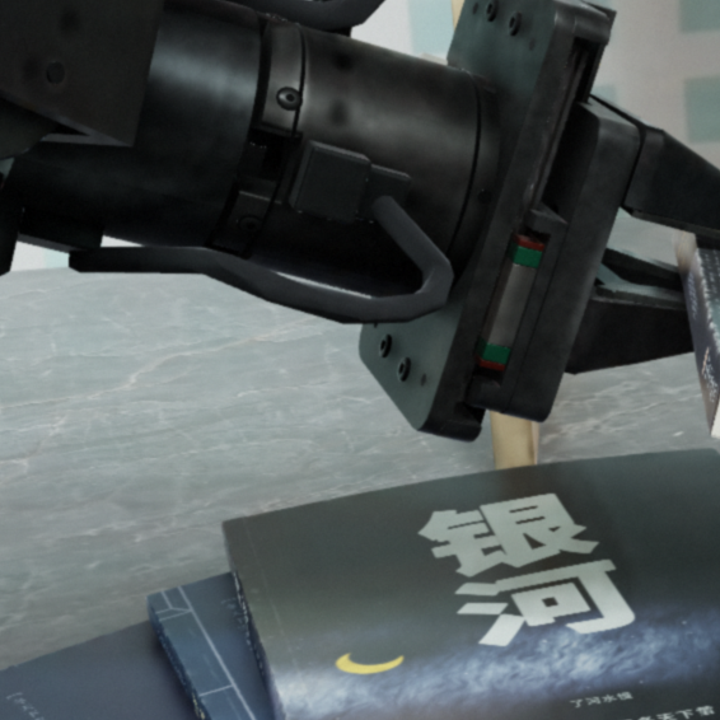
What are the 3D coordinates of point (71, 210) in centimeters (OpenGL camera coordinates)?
(-6.2, 3.2, -53.0)

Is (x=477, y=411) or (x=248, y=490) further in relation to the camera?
(x=248, y=490)

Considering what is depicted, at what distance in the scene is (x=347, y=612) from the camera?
631 millimetres

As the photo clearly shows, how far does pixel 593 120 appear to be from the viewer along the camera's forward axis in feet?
1.78

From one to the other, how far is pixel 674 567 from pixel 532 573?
37 millimetres

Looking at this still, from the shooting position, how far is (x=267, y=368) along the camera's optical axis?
92.9cm

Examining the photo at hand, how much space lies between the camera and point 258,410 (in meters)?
0.88

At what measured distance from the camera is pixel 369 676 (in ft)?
1.93

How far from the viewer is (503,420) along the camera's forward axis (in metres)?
0.79

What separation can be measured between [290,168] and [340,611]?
0.483 ft

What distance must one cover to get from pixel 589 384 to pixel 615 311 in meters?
0.32

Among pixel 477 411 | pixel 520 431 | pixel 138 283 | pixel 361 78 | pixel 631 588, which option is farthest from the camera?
pixel 138 283

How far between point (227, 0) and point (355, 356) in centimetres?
39.3

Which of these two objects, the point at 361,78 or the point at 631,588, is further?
the point at 631,588

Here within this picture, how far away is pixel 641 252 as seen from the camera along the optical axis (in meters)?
1.02

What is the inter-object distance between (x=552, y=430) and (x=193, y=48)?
13.22 inches

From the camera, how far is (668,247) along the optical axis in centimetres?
102.4

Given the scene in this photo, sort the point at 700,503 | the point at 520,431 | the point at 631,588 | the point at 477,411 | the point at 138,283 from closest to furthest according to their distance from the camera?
the point at 477,411, the point at 631,588, the point at 700,503, the point at 520,431, the point at 138,283

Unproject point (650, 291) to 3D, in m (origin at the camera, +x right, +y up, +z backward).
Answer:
(0.067, 0.016, -0.564)

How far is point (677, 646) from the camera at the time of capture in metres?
0.59

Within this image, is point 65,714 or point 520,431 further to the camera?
point 520,431

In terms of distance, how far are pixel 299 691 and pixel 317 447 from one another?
26.4 centimetres

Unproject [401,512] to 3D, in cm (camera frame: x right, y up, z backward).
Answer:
(1.2, -4.3, -68.6)
